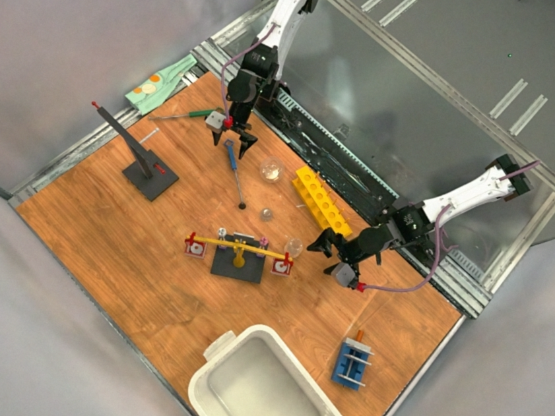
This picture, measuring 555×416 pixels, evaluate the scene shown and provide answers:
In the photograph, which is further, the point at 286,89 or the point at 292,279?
the point at 286,89

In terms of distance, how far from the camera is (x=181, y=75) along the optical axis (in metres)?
1.275

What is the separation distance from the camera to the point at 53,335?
65.5cm

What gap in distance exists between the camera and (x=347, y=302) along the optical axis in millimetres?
1108

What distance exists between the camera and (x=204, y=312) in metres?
1.059

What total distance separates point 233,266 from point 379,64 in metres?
0.879

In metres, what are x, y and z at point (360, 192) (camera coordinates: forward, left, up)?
(1.215, -0.261, 0.050)

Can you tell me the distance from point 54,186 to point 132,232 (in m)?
0.268

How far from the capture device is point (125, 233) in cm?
110.3

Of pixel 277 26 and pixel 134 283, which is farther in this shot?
pixel 134 283

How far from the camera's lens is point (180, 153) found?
47.04 inches

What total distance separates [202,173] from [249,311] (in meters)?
0.438

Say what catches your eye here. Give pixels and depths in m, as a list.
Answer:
- yellow test tube rack (303, 183): 1.104 m
- light green cloth (138, 99): 1.220 m
- clear glass flask (274, 164): 1.208 m
- yellow beam (241, 246): 0.887 m
- dark grey stand (144, 171): 1.101 m

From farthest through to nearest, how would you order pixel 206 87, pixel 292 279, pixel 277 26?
pixel 206 87 > pixel 292 279 > pixel 277 26

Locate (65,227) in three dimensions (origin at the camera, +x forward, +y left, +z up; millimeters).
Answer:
(1090, 602, -56)

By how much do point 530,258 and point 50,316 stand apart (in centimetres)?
126.0

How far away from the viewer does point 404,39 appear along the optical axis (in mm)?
2397

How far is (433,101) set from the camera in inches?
53.11
